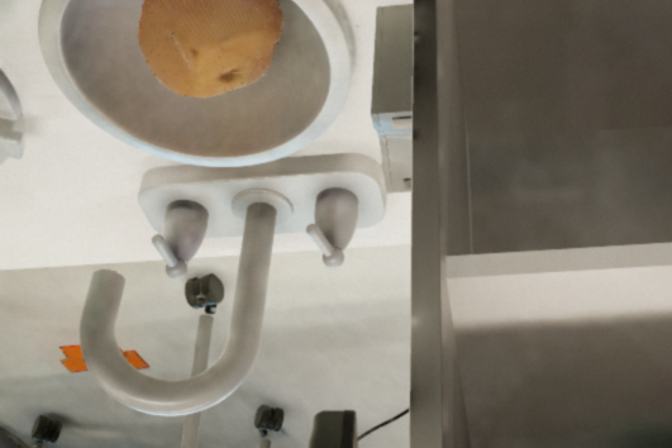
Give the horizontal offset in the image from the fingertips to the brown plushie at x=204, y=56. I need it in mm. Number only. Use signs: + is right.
-134
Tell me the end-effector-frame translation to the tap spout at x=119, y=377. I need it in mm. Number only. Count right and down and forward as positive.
-181, 117, 298
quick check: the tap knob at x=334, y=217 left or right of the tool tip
left
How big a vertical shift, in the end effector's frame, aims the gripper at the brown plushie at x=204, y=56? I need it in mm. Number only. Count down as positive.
-49
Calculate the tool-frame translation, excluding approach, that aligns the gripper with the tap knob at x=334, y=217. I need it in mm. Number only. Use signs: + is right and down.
-72, 50
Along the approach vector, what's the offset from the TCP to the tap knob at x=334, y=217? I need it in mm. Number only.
391
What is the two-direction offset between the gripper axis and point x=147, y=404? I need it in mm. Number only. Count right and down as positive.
-166, 130
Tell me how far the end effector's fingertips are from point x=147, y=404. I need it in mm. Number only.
363
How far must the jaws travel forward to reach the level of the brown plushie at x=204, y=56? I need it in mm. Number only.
333
